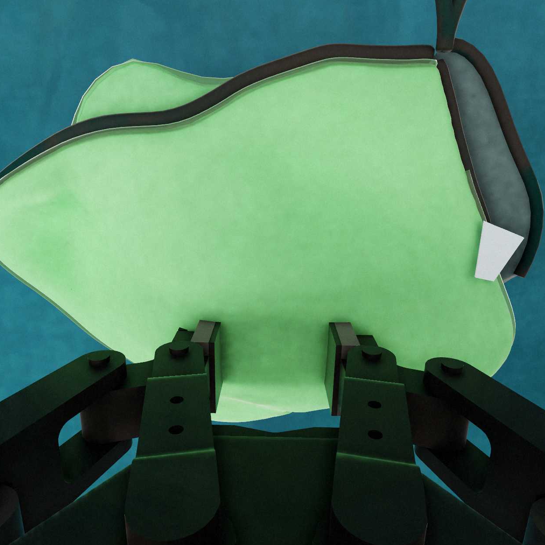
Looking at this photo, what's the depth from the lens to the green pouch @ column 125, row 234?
151 mm
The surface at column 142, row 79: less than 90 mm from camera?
no
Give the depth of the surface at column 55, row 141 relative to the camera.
157 mm
